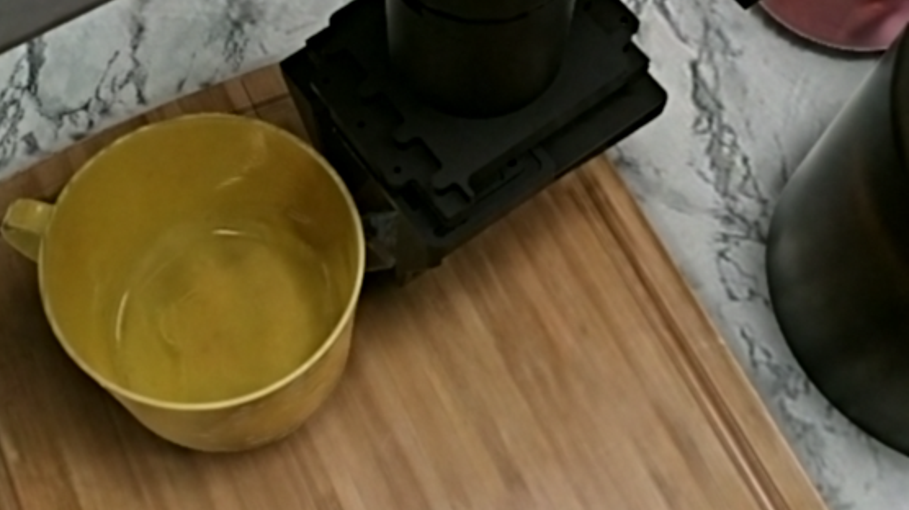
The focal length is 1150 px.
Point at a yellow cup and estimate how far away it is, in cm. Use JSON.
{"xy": [259, 299], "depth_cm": 46.1}
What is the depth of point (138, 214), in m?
0.438
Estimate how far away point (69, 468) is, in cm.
43.6
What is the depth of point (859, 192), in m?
0.400
